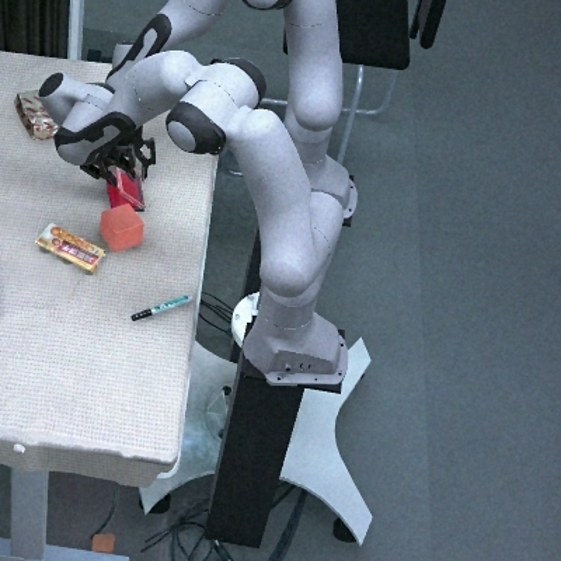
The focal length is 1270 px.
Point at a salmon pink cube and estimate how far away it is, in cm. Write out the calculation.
Pixel: (114, 229)
Edges: (115, 207), (128, 248)
Size in pixels = sqrt((128 - 115)**2 + (248 - 207)**2) = 43 px
Real size ~ 9.6 cm
Distance = focal length * real size / size in pixels = 1270 * 9.6 / 43 = 283.5 cm
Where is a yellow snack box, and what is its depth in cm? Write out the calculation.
Pixel: (93, 255)
Edges: (43, 232), (99, 261)
Size in pixels = sqrt((99 - 43)**2 + (261 - 232)**2) = 63 px
Real size ~ 14.8 cm
Distance = focal length * real size / size in pixels = 1270 * 14.8 / 63 = 298.3 cm
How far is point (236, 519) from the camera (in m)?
3.107
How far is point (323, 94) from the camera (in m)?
2.707
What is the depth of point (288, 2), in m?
2.583
